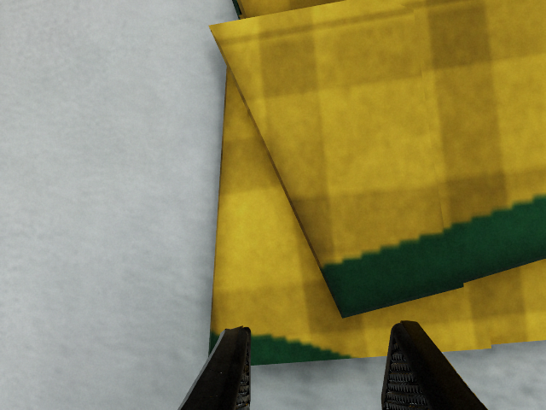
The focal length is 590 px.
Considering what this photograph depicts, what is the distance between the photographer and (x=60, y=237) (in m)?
0.180

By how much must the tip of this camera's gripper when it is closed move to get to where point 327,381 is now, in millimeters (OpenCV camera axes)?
(6, 18, 51)

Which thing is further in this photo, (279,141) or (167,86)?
(167,86)

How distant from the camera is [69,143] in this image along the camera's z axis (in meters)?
0.180

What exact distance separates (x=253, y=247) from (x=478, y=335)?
0.199 feet

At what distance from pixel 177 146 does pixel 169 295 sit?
0.044m

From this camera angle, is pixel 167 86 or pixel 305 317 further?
pixel 167 86

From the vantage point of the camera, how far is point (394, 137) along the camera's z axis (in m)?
0.141

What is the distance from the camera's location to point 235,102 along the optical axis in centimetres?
15.6

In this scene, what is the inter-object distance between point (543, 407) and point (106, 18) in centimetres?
16.5

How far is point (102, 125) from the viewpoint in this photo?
178mm

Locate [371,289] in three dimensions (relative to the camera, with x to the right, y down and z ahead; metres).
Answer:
(0.024, 0.021, 0.144)

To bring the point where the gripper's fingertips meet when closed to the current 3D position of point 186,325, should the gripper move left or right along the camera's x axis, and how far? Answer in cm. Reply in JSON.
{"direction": "left", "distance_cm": 3.4}

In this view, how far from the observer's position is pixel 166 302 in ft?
0.567

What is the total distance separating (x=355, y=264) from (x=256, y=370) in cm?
4.7

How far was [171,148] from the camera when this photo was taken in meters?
0.173

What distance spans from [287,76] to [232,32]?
1.9 cm

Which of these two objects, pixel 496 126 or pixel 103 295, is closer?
pixel 496 126

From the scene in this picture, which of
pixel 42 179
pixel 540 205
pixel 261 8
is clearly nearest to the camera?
pixel 540 205

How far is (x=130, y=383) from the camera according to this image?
0.175 metres

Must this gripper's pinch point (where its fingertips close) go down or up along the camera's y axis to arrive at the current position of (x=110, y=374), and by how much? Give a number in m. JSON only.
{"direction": "down", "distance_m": 0.020}

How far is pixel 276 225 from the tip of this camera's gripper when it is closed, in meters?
0.049

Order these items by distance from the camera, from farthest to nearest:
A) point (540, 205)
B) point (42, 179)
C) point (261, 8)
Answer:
point (42, 179), point (261, 8), point (540, 205)

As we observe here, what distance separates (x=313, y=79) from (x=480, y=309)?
0.070 metres

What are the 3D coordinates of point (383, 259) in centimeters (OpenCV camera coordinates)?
(2.7, 1.3, 14.3)

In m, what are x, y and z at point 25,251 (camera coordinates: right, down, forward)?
(-0.077, 0.014, 0.182)

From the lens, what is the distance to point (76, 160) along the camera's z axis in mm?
179
